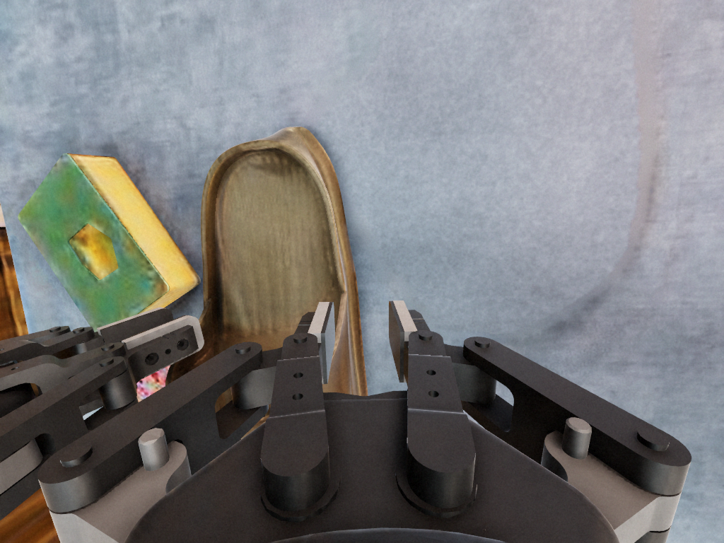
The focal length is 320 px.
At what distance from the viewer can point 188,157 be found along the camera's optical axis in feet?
0.77

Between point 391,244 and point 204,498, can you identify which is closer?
point 204,498

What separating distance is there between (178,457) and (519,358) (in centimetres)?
9.6

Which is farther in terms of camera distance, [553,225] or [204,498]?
[553,225]

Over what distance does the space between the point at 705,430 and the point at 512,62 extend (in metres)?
0.24

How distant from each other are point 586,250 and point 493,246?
0.05 m

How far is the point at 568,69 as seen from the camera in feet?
0.56

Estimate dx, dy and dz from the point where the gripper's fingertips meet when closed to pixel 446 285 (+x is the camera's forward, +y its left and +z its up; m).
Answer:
(0.052, -0.054, 0.017)

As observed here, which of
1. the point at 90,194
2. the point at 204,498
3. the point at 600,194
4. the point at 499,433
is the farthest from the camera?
the point at 90,194

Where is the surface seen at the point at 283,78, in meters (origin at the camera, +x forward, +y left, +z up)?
(0.207, 0.050, 0.123)

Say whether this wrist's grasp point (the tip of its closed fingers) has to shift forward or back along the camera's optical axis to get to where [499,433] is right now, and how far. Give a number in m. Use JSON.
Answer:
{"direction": "back", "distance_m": 0.055}

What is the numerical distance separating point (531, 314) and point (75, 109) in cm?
36.3

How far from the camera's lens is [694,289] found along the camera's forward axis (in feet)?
0.57

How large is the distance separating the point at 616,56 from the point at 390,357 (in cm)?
21.0

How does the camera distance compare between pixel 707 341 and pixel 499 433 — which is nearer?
pixel 499 433

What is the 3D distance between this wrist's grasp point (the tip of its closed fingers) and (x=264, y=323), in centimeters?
9.2

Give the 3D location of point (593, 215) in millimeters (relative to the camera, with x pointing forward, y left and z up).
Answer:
(179, -128, 31)

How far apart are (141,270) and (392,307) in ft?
0.61

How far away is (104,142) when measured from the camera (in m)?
0.25

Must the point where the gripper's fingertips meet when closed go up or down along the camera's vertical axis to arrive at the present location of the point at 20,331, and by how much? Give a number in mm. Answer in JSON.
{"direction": "down", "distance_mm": 47}

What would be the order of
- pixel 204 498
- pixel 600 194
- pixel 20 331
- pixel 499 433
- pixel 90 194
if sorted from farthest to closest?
pixel 20 331 → pixel 90 194 → pixel 600 194 → pixel 499 433 → pixel 204 498

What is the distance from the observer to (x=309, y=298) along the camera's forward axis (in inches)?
8.18

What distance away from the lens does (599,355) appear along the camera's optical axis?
193 millimetres

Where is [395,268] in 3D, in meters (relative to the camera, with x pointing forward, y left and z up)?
(0.213, -0.022, 0.002)

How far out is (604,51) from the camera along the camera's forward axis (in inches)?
6.48

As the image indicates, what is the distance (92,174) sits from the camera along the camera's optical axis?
229 millimetres

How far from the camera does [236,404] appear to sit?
0.11 meters
